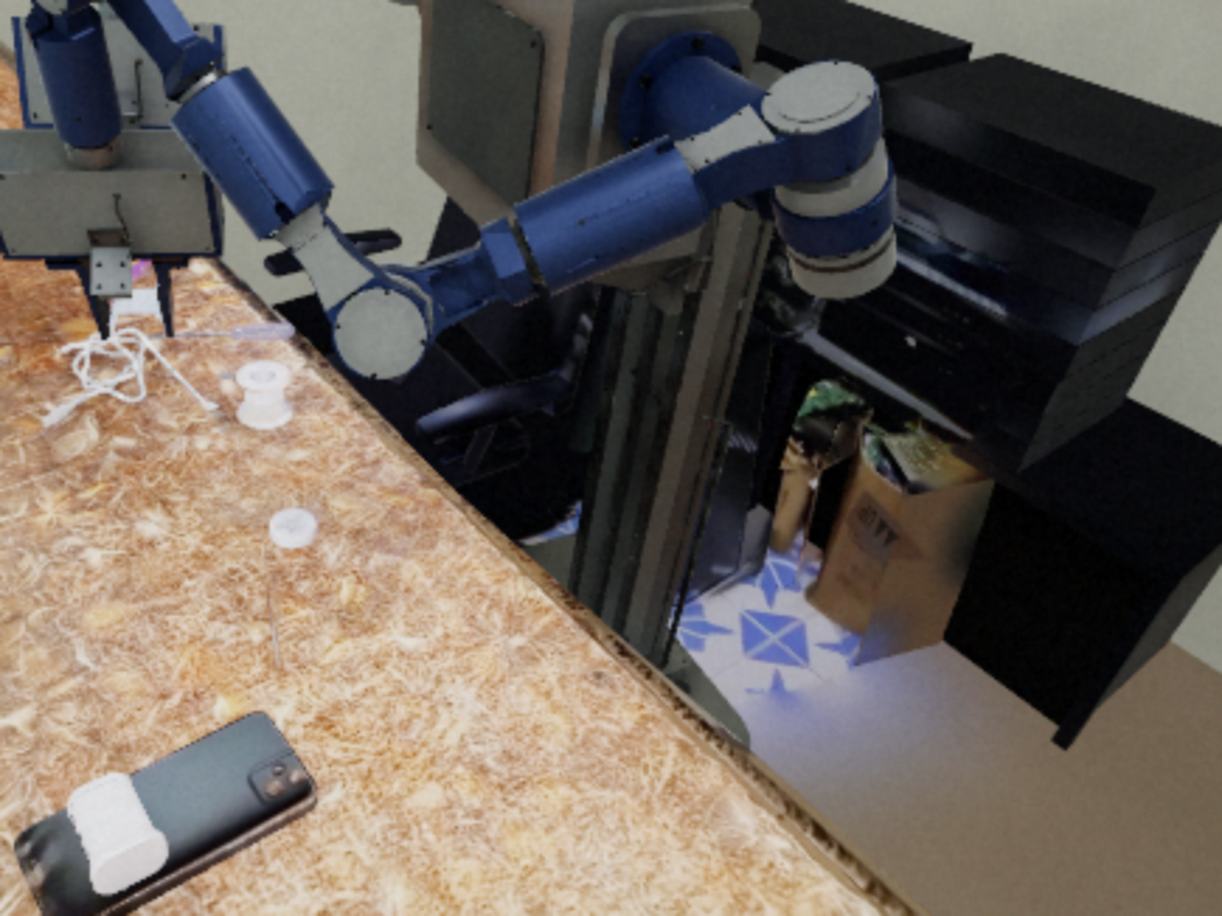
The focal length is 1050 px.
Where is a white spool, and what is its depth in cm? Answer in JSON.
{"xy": [257, 411], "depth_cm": 97.4}
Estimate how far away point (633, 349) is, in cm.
136.1
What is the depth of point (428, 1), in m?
1.043
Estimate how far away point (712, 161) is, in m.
0.673
